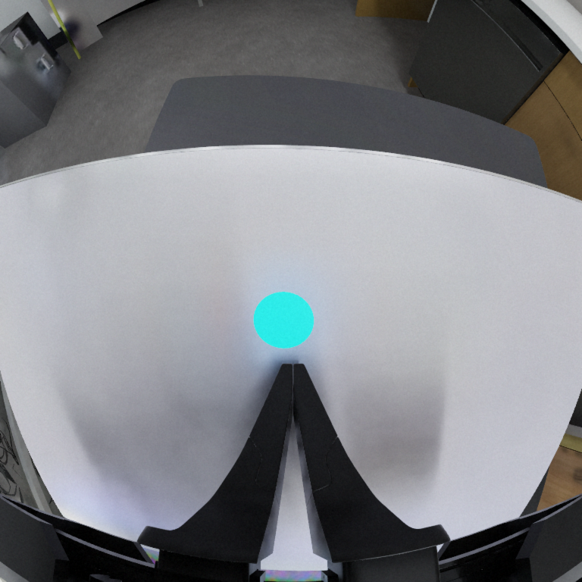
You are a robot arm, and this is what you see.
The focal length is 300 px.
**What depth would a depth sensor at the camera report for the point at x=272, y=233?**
109 mm

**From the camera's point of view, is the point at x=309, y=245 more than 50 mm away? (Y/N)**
Y

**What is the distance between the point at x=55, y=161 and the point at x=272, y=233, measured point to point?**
1915 mm

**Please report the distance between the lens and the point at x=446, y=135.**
333 mm

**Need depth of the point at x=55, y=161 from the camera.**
1231 mm

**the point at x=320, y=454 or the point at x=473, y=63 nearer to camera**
The point at x=320, y=454

